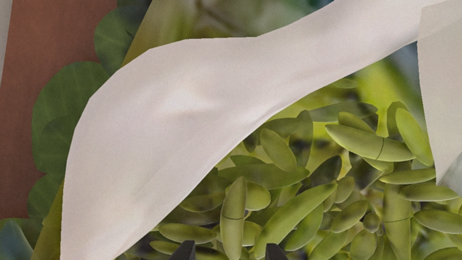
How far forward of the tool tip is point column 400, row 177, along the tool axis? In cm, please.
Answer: ~3.7 cm
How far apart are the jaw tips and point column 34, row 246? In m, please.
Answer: ~0.150 m
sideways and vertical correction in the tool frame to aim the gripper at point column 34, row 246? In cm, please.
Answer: left: 11.0 cm; down: 6.7 cm
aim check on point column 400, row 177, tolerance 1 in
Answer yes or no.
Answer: no
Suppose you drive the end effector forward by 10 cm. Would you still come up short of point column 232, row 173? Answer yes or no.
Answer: no
